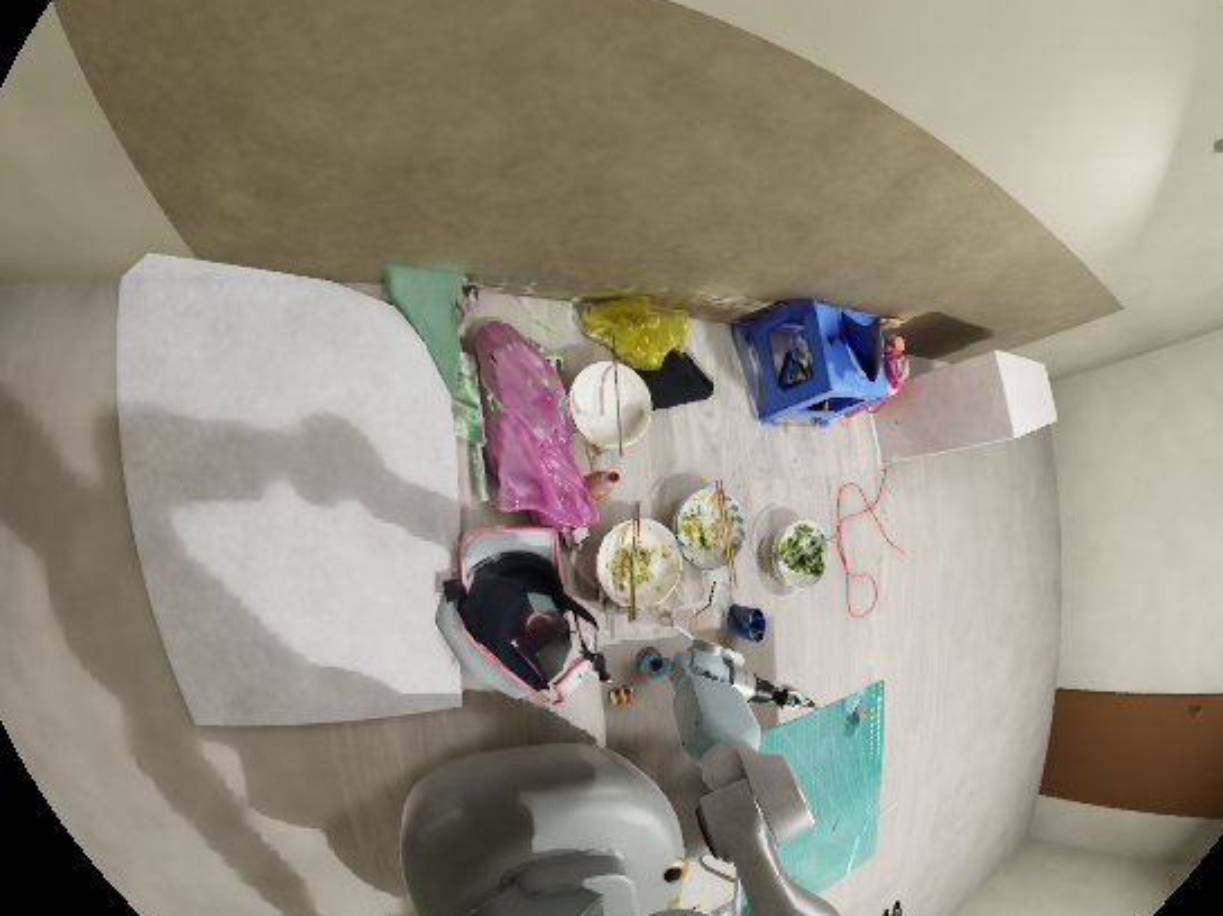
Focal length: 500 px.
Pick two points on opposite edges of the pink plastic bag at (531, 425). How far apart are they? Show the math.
Physical span ~ 21.7 cm
Opposite edges: (469, 440), (570, 417)
Apparent span = sqrt((570 - 469)**2 + (440 - 417)**2) = 104 px
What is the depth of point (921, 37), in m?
0.410
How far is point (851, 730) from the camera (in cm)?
88.5
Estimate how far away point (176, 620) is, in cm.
62.0
